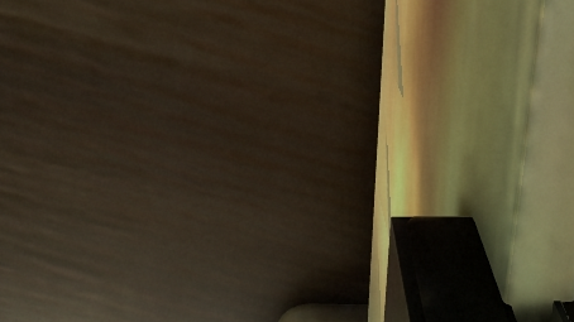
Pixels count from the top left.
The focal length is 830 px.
### Let me know the depth of the spot at pixel x=493, y=81. Give it in m. Just the number.
0.063

### Am I right that the spot at pixel x=17, y=169 is closer to the camera than the spot at pixel x=386, y=14, or not?
no

### How far away from the viewer does the spot at pixel x=357, y=116 sit (m)? Just the number.
0.157

### dist the spot at pixel x=134, y=197 to the spot at pixel x=357, y=116 (m)? Just the number.
0.047

### I'd like to know which is nearer the camera: the spot at pixel x=300, y=307 or the spot at pixel x=376, y=270.
spot at pixel x=376, y=270

### How far does the camera sit from the spot at pixel x=134, y=197 (m)? Just the number.
0.165

### For the log: distance between the spot at pixel x=300, y=307 and the spot at pixel x=17, y=169 (m)? Just the number.
0.064

